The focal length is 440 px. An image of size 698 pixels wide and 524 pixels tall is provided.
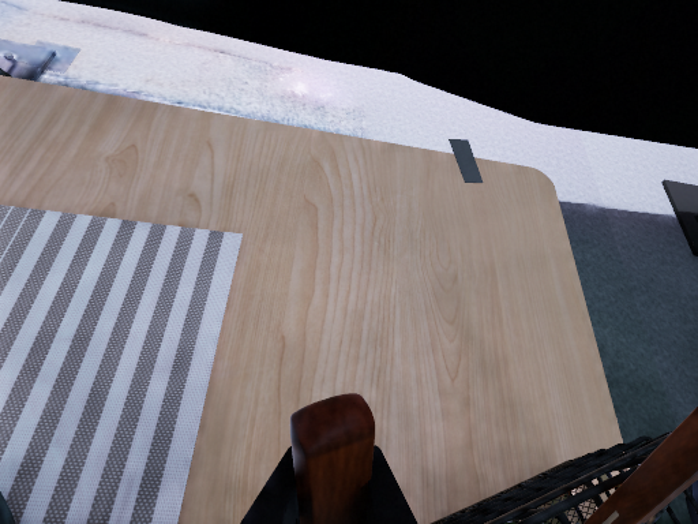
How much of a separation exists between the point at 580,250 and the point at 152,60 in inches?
55.48

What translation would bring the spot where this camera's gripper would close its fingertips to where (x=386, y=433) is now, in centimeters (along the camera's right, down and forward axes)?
(2.9, 6.6, 18.9)

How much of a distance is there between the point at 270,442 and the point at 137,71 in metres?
1.389

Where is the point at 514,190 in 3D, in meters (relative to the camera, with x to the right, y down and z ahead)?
(0.168, -0.072, 0.444)

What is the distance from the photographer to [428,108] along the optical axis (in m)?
1.478

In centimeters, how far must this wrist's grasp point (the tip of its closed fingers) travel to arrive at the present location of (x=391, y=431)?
20.4

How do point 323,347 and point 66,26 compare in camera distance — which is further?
point 66,26

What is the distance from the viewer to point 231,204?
376 mm

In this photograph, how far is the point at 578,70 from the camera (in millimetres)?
1111

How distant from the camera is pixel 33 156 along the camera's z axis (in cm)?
36.8

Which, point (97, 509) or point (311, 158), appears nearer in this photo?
point (97, 509)

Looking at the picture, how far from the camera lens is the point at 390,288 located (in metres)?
0.357

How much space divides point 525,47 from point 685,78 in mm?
424

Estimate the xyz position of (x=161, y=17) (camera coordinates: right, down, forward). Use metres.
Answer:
(-0.511, -0.667, 1.194)

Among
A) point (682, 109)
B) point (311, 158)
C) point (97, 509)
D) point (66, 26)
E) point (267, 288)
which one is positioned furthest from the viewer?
point (66, 26)

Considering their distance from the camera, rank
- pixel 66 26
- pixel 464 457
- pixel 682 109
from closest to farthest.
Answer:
pixel 464 457 → pixel 682 109 → pixel 66 26

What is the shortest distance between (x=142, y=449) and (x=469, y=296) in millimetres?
261

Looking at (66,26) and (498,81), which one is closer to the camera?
(498,81)

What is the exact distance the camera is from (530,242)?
410 mm

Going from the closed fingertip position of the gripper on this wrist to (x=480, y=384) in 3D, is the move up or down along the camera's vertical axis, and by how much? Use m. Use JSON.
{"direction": "down", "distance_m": 0.042}

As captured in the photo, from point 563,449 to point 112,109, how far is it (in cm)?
47.5

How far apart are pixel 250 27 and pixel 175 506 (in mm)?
1227

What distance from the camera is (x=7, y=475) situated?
24.6 cm

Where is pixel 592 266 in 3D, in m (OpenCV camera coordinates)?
(0.680, 0.013, 1.225)

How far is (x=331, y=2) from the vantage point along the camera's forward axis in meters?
1.104

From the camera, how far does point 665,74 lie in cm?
111.3

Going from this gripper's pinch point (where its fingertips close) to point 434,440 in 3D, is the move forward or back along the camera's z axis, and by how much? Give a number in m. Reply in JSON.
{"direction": "forward", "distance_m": 0.192}
